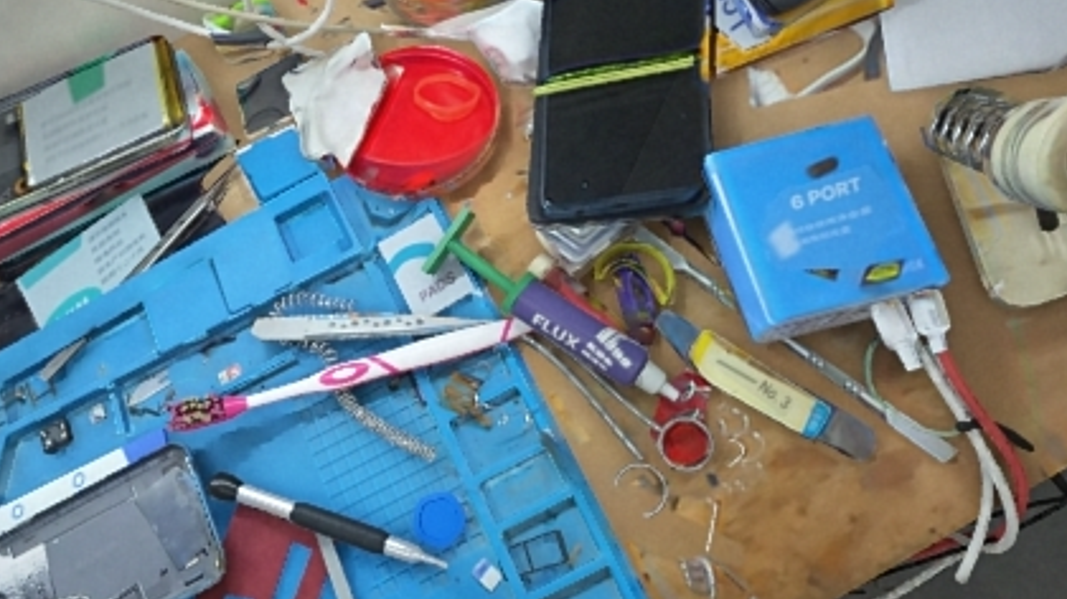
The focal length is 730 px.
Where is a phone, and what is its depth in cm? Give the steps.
Position in the image: (626, 16)
Edges: (536, 77), (708, 72)
Size in the image = √((708 − 536)² + (77 − 72)²) = 172 px
Physical size ≈ 9.2 cm
Depth = focal length × physical size ÷ size in the image = 730 × 9.2 ÷ 172 = 39.0 cm
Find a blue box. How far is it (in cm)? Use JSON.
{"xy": [862, 229], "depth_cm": 33.6}
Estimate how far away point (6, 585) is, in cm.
38.0
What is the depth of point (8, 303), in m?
0.44
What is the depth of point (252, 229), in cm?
41.8
